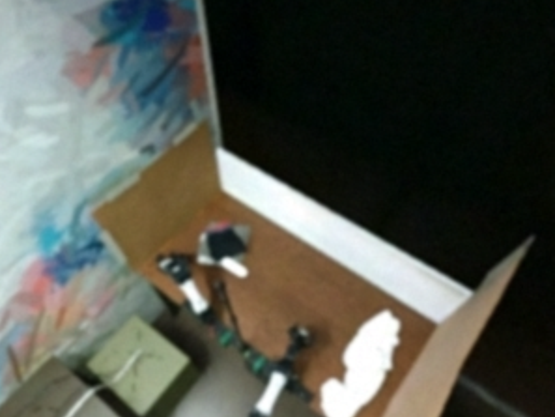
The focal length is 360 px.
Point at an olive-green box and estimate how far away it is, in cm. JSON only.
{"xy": [165, 374], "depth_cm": 212.7}
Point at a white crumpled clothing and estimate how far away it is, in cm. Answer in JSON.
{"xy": [344, 401], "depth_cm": 180.4}
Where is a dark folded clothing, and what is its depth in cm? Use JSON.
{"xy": [221, 236], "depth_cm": 220.8}
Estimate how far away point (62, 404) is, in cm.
182.3
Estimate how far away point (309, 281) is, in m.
2.174
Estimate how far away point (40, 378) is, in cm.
188.6
